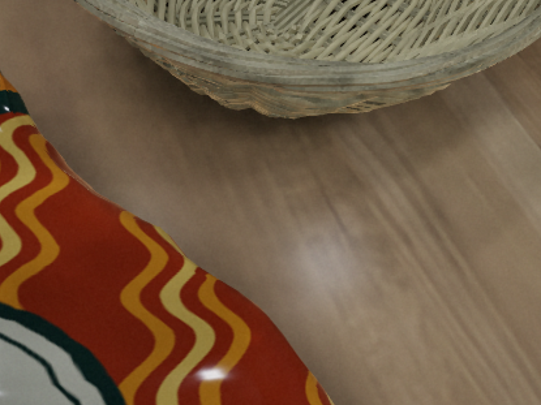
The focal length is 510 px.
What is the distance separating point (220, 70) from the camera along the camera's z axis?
106 millimetres

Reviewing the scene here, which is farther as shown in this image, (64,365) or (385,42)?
(385,42)

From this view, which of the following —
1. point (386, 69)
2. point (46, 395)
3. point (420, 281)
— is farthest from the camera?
point (420, 281)

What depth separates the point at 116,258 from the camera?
3.83 inches

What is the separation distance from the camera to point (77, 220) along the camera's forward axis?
101 mm

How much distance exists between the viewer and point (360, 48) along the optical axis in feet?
0.615

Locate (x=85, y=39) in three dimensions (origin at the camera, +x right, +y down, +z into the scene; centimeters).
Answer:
(-6.2, -5.5, 17.7)

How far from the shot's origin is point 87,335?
0.085m

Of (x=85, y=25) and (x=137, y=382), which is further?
(x=85, y=25)

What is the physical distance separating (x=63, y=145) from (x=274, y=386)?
100 millimetres

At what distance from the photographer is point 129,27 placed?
0.107 metres

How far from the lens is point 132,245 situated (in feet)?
0.328

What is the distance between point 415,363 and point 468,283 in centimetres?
3.2

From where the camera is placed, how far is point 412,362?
13.0cm

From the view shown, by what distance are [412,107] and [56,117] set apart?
0.120m

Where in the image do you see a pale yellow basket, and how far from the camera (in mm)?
[198, 61], 106 mm

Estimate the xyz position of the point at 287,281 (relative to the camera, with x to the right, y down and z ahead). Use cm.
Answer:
(0.5, 2.1, 13.8)
